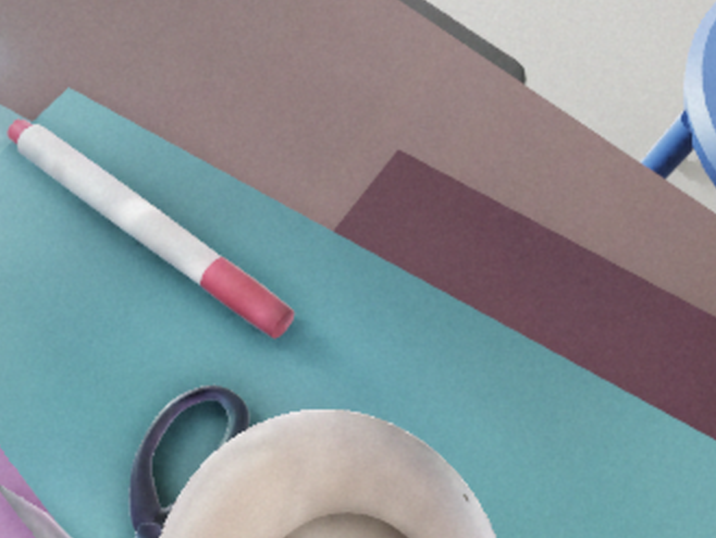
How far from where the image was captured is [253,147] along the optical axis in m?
0.326

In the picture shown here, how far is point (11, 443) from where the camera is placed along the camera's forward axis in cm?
27.6

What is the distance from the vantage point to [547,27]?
1.298m

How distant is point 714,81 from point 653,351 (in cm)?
48.5

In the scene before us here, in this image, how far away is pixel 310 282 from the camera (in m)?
0.298

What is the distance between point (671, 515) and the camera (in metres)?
0.260

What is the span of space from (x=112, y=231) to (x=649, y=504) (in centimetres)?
20.7

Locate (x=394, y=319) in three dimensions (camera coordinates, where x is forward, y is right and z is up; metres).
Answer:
(0.291, 0.013, -0.018)

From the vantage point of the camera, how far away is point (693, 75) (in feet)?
2.301

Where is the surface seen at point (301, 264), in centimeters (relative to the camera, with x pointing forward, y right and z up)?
(30.1, -2.0, 0.1)

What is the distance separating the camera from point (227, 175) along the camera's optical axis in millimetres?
319

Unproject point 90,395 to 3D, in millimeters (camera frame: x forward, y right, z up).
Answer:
(282, -89, -43)

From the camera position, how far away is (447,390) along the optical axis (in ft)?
0.917

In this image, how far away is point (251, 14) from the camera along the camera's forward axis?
354 millimetres
